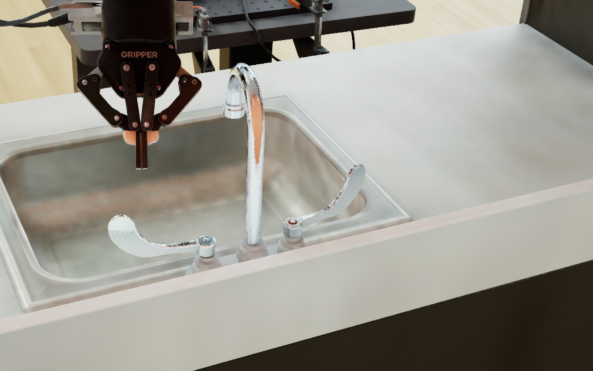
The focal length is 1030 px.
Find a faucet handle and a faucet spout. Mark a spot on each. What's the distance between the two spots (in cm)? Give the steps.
Faucet handle: at (205, 244), depth ≈ 108.8 cm
Faucet spout: at (248, 85), depth ≈ 103.3 cm
Difference in the image plane ≈ 17.0 cm
Depth difference = 108.8 − 103.3 = 5.5 cm
Total distance = √(difference in the image plane² + depth difference²) = √(17.0² + 5.5²) = 17.9 cm
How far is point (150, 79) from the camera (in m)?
1.026
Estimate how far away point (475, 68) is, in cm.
165.6
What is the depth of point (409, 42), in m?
1.732
